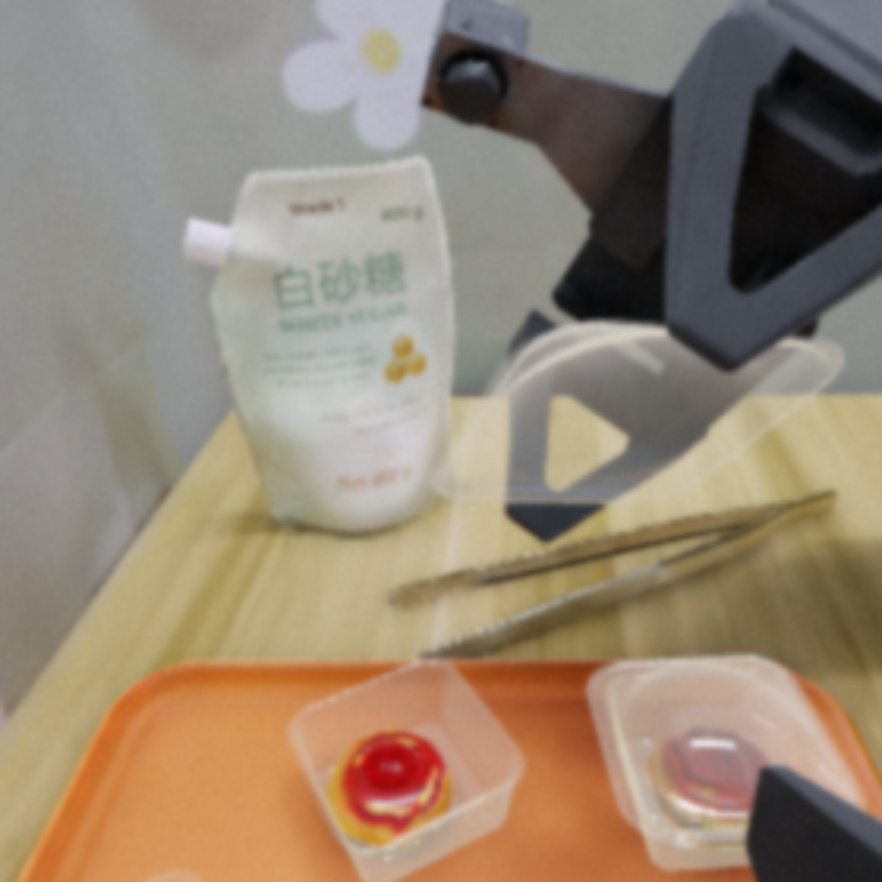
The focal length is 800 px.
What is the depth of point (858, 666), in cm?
34.6
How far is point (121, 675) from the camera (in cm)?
36.7
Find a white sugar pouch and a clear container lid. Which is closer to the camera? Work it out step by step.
White sugar pouch: at (322, 307), depth: about 41.4 cm
Clear container lid: at (581, 382), depth: about 19.6 cm
Compare the depths: 19.6 < 41.4
Closer to the camera: clear container lid
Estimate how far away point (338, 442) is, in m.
0.431
